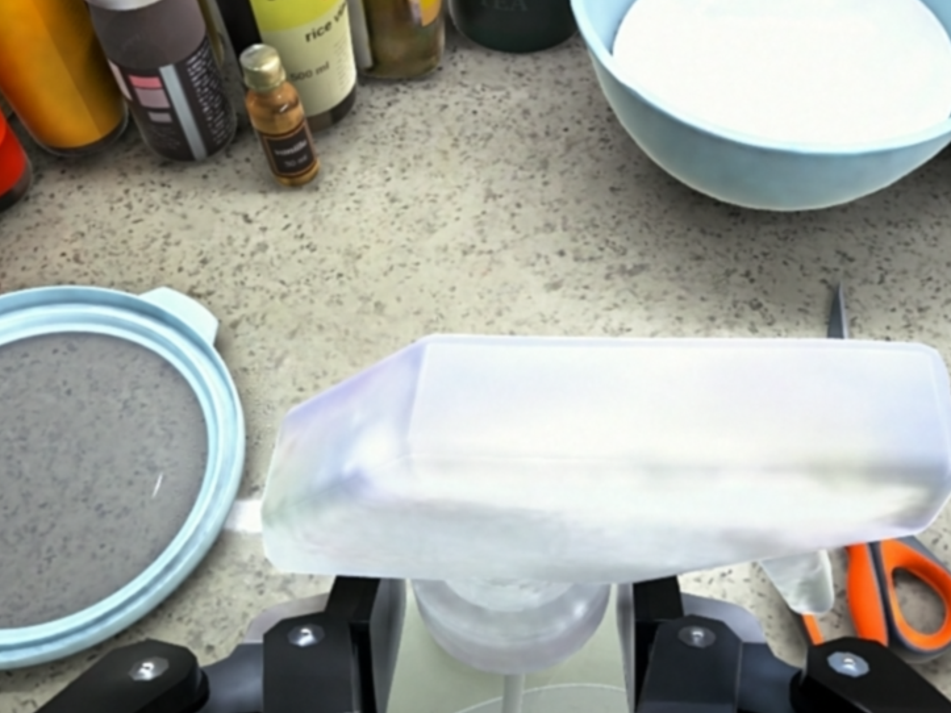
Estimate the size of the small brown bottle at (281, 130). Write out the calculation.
True size ≈ 7.5 cm
Endpoints: (253, 46), (300, 185)
Size in pixels = sqrt((300 - 253)^2 + (185 - 46)^2) = 147 px
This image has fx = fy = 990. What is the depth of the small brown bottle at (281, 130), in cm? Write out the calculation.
Distance = focal length * true size / size in pixels = 990 * 7.5 / 147 = 50.5 cm
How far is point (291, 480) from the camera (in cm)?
13.1
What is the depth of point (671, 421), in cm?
11.7
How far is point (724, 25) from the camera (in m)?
0.559
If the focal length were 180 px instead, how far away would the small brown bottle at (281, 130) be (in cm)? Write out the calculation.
Distance = focal length * true size / size in pixels = 180 * 7.5 / 147 = 9.2 cm
